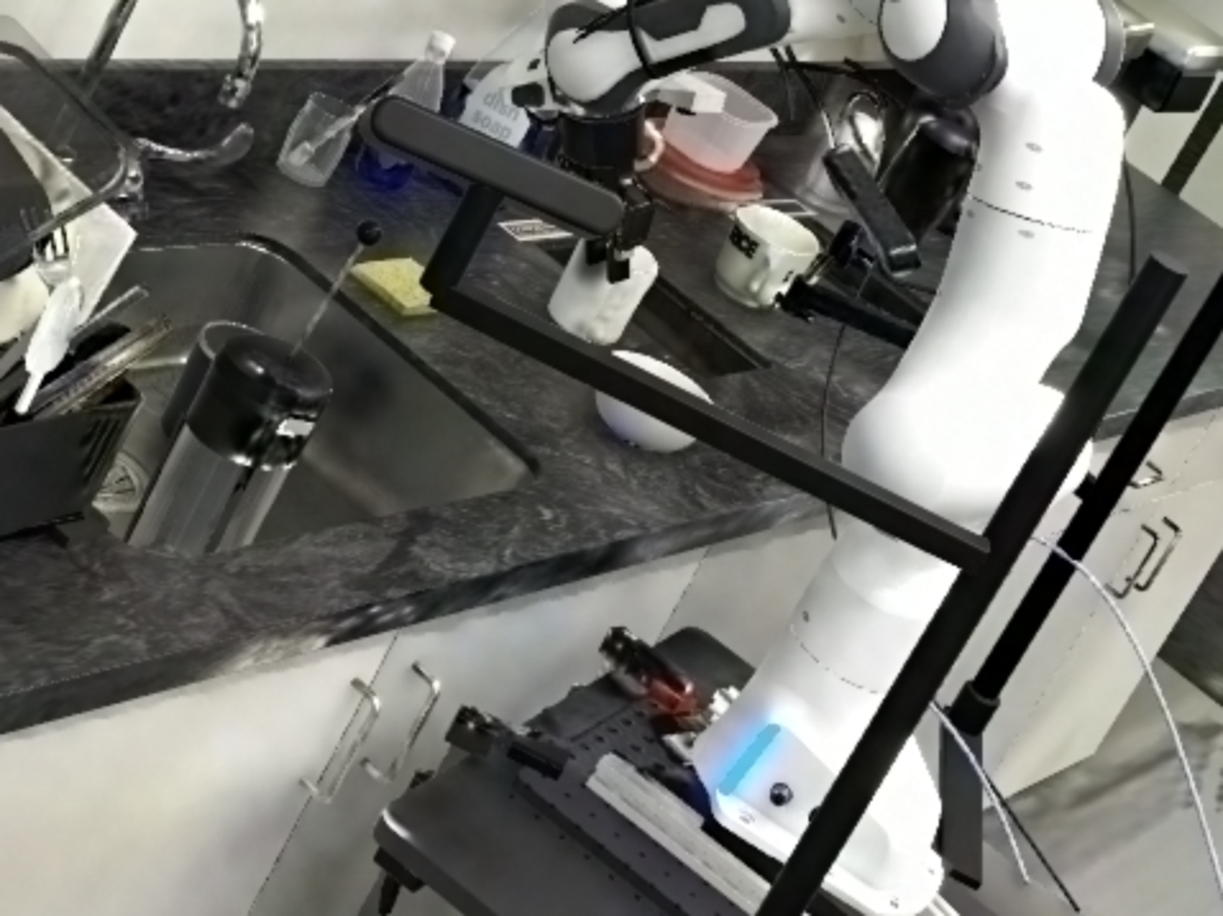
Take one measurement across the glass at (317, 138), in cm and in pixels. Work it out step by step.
Physical size ≈ 9.2 cm
Opposite edges: (297, 181), (337, 99)
Size in the image = √((337 - 297)² + (181 - 99)²) = 91 px
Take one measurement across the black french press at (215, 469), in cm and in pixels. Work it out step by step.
Physical size ≈ 9.5 cm
Opposite edges: (166, 445), (273, 498)
Size in the image = √((273 - 166)² + (498 - 445)²) = 119 px
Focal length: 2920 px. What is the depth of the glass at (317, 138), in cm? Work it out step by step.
Depth = focal length · physical size / size in the image = 2920 · 9.2 / 91 = 295.2 cm
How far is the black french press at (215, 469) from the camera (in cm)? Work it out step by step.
Depth = focal length · physical size / size in the image = 2920 · 9.5 / 119 = 233.1 cm
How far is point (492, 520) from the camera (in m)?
2.44
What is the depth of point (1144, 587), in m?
3.94
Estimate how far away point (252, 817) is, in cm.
230.4
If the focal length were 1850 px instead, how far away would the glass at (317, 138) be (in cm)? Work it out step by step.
Depth = focal length · physical size / size in the image = 1850 · 9.2 / 91 = 187.0 cm
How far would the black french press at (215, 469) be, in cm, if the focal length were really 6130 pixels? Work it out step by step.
Depth = focal length · physical size / size in the image = 6130 · 9.5 / 119 = 489.4 cm
